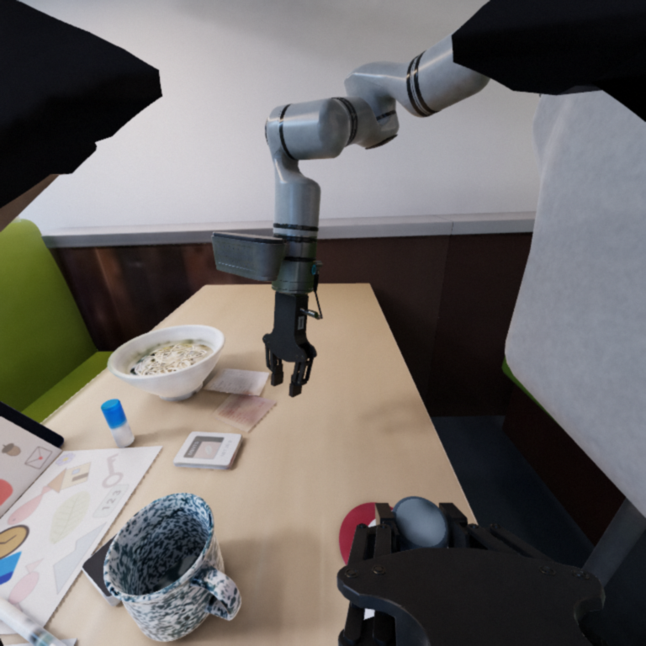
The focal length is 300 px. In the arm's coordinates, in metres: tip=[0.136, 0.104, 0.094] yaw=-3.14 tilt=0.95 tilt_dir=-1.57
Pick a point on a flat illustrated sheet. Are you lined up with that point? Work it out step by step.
Flat illustrated sheet: at (57, 547)
Going straight down, the gripper lands at: (396, 629)
Offset right in the picture ≈ -0.372 m
Offset up in the picture ≈ 0.092 m
Picture right, in the arm's axes = (cos(yaw), sin(yaw)) = (cos(-3.14), sin(-3.14)) = (-1.000, -0.002)
Picture up, in the arm's axes = (-sin(yaw), cos(yaw)) = (0.002, -1.000)
Move = offset right * picture right + offset up * picture up = -0.372 * (-1.000, -0.002) + 0.092 * (0.002, -1.000) = (0.372, -0.091) m
New position = tip + move = (0.136, 0.104) + (0.372, -0.091) = (0.508, 0.013) m
Distance to move = sqrt(0.372^2 + (-0.091)^2) = 0.383 m
Lined up (within 0.02 m)? 0.383 >= 0.02, so no
